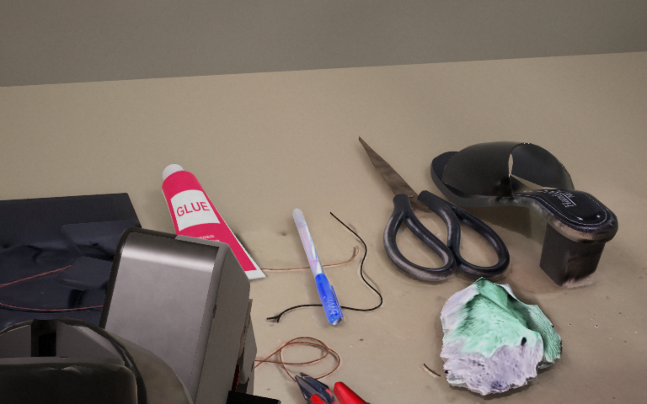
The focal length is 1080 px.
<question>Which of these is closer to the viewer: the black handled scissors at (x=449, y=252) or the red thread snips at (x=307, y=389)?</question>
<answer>The red thread snips</answer>
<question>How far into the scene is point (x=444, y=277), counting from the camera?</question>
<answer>86.8cm</answer>
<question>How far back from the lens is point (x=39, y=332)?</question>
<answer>28.9cm</answer>
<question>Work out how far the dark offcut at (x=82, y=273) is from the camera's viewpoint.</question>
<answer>79.8cm</answer>
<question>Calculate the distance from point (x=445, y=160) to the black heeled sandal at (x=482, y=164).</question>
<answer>9.0cm</answer>
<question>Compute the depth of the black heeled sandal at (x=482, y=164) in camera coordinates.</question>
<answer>94.2cm</answer>
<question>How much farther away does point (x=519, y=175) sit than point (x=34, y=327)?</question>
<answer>72.9cm</answer>
